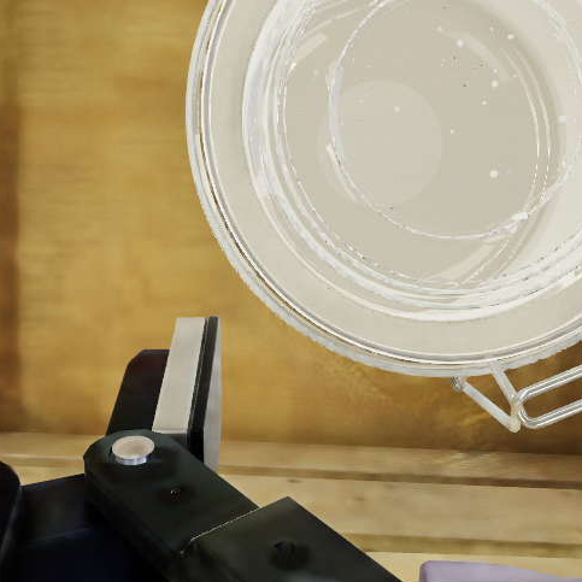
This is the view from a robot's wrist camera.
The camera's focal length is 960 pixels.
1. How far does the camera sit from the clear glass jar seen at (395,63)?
It's roughly 16.6 cm from the lens.
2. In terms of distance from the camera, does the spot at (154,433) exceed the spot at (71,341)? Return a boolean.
false
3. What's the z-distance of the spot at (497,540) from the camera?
Maybe 19.2 cm.
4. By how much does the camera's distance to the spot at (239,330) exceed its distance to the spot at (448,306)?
10.0 cm farther.
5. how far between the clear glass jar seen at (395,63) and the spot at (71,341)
13.8 cm or so.
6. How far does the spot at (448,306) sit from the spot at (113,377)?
My estimate is 12.8 cm.
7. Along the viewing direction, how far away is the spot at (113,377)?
The depth is 26.7 cm.
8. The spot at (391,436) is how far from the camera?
Maybe 26.9 cm.
